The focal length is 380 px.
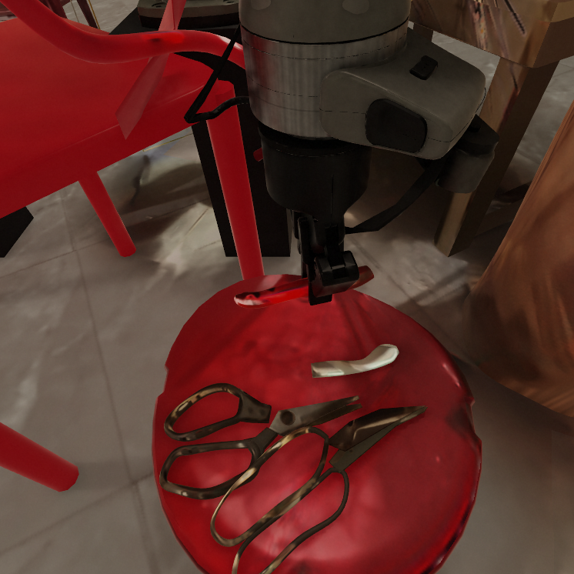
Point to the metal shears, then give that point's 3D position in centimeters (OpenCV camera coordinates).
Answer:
[360, 435], at (7.0, 14.0, 36.3)

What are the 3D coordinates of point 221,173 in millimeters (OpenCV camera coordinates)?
(-78, -136, 457)

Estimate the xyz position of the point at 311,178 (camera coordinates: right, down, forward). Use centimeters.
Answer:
(1.5, -6.8, 23.6)

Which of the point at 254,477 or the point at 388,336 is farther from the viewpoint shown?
the point at 388,336

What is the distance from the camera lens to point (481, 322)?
1.825 feet

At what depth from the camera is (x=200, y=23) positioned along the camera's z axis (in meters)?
0.414

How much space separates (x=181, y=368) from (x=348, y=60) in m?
0.355

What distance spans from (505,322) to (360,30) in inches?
18.00

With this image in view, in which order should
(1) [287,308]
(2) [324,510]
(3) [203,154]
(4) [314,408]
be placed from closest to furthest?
(2) [324,510]
(4) [314,408]
(1) [287,308]
(3) [203,154]

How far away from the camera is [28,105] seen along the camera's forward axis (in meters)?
0.360

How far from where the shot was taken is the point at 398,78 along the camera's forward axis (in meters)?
0.183

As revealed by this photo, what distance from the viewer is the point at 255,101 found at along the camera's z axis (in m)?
0.213

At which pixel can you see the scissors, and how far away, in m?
(300, 414), 0.385 m

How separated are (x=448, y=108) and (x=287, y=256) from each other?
0.584m

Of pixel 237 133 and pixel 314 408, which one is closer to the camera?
pixel 314 408

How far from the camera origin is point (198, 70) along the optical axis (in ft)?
1.271

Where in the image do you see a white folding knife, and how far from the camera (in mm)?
[388,355], 418 mm

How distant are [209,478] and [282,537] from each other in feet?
0.274

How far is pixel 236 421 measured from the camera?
1.261 feet

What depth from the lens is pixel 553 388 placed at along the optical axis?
1.625 feet
